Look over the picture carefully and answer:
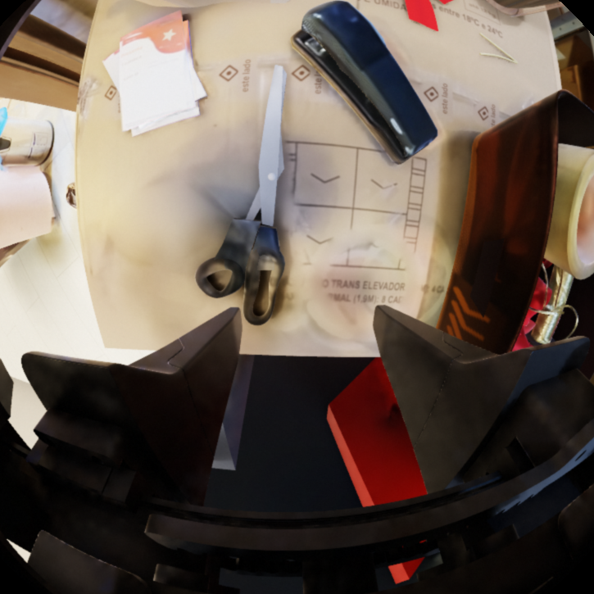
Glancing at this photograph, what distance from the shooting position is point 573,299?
19.6cm

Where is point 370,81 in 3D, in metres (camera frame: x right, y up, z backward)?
(0.046, 0.131, -0.126)

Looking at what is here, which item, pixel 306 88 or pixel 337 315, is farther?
pixel 337 315

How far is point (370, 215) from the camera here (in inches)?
8.22

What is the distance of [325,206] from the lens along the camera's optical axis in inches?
8.08

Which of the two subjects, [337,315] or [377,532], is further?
[337,315]

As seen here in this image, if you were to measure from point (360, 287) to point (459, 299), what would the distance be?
0.091m

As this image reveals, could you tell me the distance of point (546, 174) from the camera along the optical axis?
0.095m

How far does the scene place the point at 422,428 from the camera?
0.230 ft

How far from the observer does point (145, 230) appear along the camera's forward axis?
8.15 inches

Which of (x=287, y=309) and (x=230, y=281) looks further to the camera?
(x=287, y=309)

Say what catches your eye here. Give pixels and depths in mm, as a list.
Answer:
- scissors (246, 259): 211 mm
- red ribbon bow (423, 14): 124 mm
- black stapler (384, 102): 135 mm
- steel pedal bin (39, 137): 717 mm

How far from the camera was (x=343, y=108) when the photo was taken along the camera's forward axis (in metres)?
0.172

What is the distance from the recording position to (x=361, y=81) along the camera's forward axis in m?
0.132

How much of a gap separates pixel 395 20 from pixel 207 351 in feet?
0.910

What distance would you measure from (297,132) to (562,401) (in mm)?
213

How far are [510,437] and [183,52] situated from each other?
0.898ft

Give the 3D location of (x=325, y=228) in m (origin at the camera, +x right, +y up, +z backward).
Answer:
(0.023, 0.054, -0.213)
